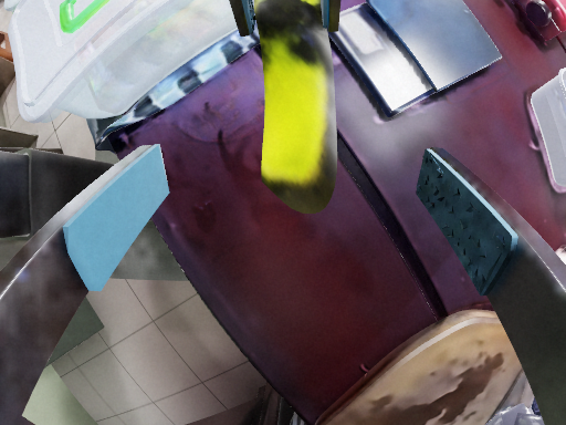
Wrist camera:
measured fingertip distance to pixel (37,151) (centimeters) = 44.5
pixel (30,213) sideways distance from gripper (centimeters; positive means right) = -38.3
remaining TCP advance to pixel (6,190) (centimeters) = 12.4
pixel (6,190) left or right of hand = left
